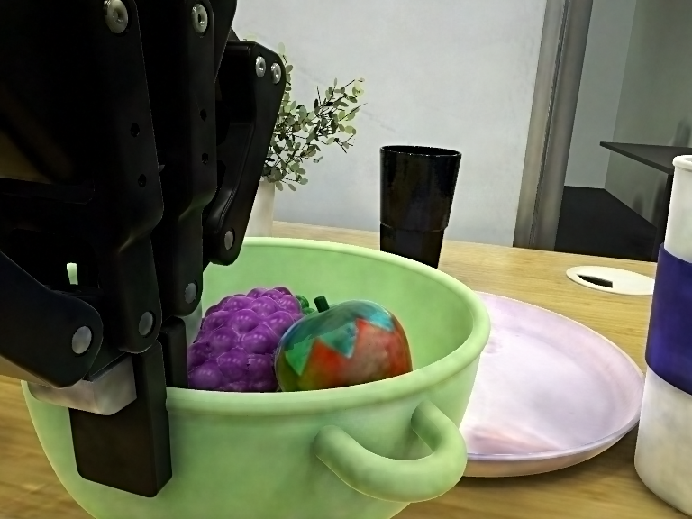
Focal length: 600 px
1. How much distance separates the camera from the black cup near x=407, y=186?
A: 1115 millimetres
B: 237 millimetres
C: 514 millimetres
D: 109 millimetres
C
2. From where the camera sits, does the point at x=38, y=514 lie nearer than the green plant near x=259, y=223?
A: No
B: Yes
B
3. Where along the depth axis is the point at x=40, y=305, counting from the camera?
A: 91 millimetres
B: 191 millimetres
A
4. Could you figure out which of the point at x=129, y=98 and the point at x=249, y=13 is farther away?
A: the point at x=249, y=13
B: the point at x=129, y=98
A
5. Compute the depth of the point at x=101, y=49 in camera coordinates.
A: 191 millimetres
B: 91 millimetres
B
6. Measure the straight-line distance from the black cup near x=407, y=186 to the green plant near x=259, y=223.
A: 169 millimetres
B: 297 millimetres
A
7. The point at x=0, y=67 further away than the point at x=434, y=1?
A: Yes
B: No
B
